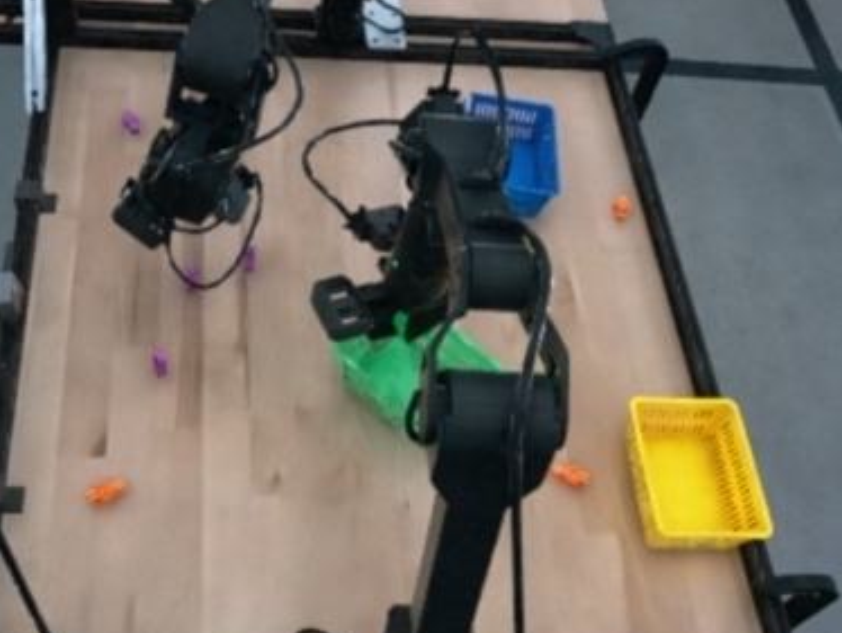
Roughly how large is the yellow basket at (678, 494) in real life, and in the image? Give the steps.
Real span ≈ 15.4 cm
Edges: (680, 399), (711, 547)
Span in the image = √((711 − 680)² + (547 − 399)²) = 151 px
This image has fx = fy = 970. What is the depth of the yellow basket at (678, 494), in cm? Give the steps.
Distance = focal length × real span / span in the image = 970 × 15.4 / 151 = 98.9 cm
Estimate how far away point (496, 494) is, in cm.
58.9
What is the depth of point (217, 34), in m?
0.835
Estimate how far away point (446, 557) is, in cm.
63.2
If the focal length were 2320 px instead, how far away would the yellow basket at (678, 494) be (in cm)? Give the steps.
Distance = focal length × real span / span in the image = 2320 × 15.4 / 151 = 236.6 cm
